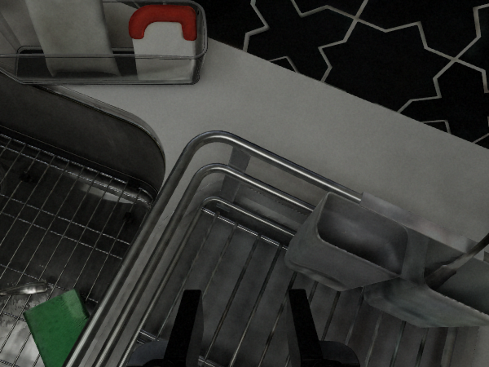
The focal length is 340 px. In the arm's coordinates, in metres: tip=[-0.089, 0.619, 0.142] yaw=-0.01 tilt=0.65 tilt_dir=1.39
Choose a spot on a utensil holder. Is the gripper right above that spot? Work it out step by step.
Utensil holder: pixel (353, 248)
Spot straight below the gripper: (220, 299)
Error right in the image ≈ 0.115 m
Error up in the image ≈ 0.045 m
Image right, in the arm's axes = (cos(yaw), sin(yaw)) = (cos(-0.01), sin(-0.01)) = (1.000, -0.010)
Image up, in the arm's axes = (-sin(yaw), cos(yaw)) = (0.010, 1.000)
Move = error right × image right + error up × image up = 0.115 × (1.000, -0.010) + 0.045 × (0.010, 1.000) = (0.115, 0.044) m
New position = tip + move = (-0.089, 0.619) + (0.115, 0.044) = (0.026, 0.663) m
Length of the move = √(0.115² + 0.044²) = 0.123 m
Lined up (within 0.02 m)? 0.123 ≥ 0.02, so no
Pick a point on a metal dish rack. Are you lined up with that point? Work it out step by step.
Metal dish rack: pixel (85, 338)
Spot straight below the gripper: (220, 299)
Error right in the image ≈ -0.088 m
Error up in the image ≈ -0.020 m
Image right, in the arm's axes = (cos(yaw), sin(yaw)) = (cos(-0.01), sin(-0.01)) = (1.000, -0.010)
Image up, in the arm's axes = (-sin(yaw), cos(yaw)) = (0.010, 1.000)
Move = error right × image right + error up × image up = -0.088 × (1.000, -0.010) + (-0.020) × (0.010, 1.000) = (-0.088, -0.019) m
New position = tip + move = (-0.089, 0.619) + (-0.088, -0.019) = (-0.177, 0.600) m
Length of the move = √((-0.088)² + (-0.019)²) = 0.090 m
Lined up (within 0.02 m)? 0.090 ≥ 0.02, so no
